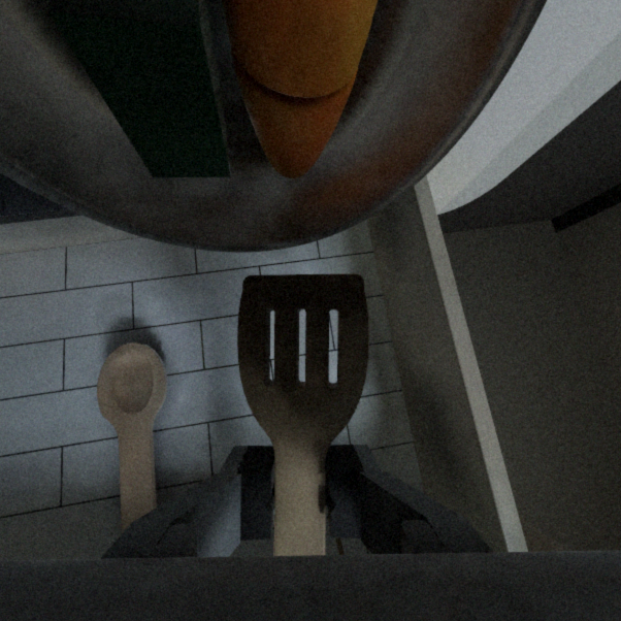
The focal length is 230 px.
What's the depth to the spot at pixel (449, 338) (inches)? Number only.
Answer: 4.4
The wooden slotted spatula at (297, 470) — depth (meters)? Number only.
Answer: 0.068
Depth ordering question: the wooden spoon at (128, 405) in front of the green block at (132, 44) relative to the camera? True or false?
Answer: False
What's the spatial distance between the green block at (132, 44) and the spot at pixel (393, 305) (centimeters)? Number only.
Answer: 16.3
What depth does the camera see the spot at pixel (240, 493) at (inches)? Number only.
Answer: 2.4
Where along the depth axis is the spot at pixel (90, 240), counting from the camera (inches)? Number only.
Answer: 6.9
